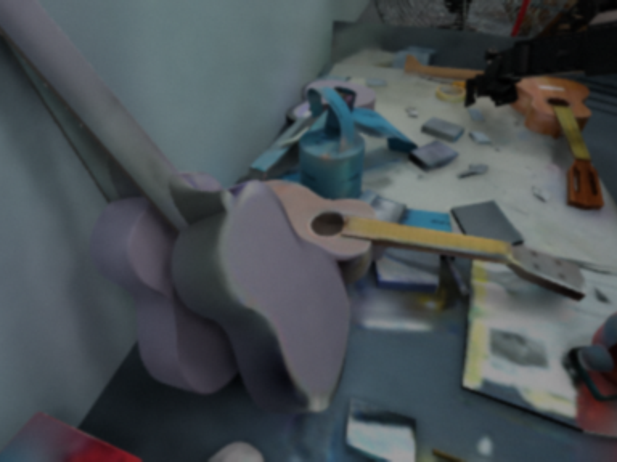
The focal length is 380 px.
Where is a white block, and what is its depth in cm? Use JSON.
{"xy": [397, 435], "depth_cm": 47.1}
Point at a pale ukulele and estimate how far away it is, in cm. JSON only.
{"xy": [349, 233], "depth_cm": 63.3}
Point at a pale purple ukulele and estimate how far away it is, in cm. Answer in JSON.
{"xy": [273, 332], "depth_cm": 39.6}
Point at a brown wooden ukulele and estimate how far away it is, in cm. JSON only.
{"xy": [567, 113], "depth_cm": 102.5}
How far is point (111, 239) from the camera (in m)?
0.37
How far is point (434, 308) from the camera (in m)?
0.63
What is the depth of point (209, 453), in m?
0.47
